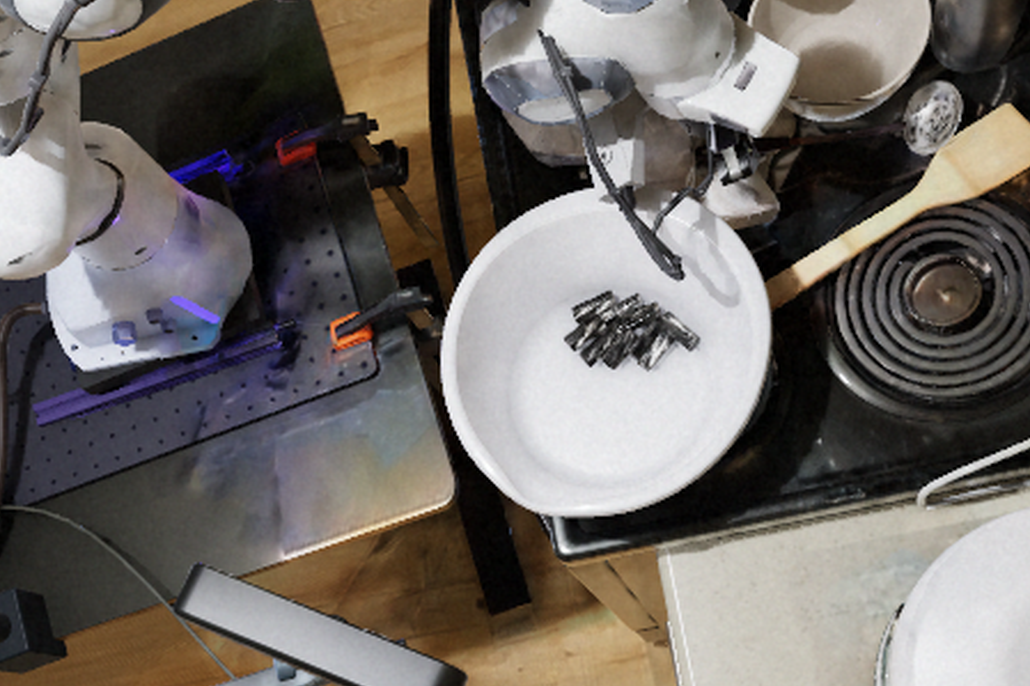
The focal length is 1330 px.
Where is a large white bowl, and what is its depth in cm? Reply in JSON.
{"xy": [528, 395], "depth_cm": 125.8}
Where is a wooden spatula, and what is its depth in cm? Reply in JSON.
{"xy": [969, 166], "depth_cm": 118.2}
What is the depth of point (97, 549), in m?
1.404
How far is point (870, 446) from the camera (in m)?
1.190
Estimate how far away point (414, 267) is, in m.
2.243
